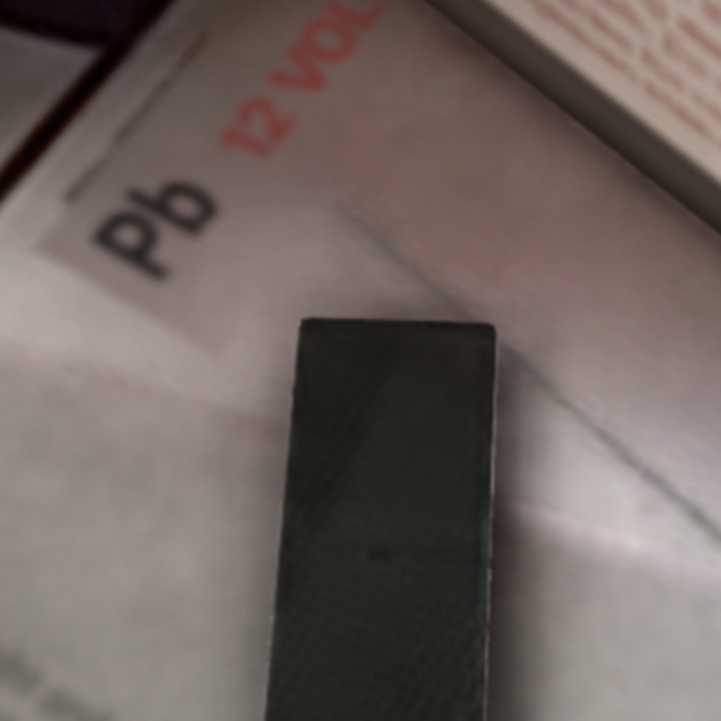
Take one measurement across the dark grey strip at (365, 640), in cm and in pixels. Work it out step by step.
Actual size ≈ 1.6 cm
Edges: (270, 637), (487, 644)
Size in the image = √((487 - 270)² + (644 - 637)²) = 217 px
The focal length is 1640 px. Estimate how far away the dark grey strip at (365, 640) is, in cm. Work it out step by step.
Depth = focal length · actual size / size in the image = 1640 · 1.6 / 217 = 12.1 cm
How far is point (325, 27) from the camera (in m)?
0.154
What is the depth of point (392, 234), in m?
0.145
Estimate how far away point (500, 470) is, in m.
0.135
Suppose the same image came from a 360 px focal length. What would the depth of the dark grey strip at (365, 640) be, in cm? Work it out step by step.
Depth = focal length · actual size / size in the image = 360 · 1.6 / 217 = 2.7 cm
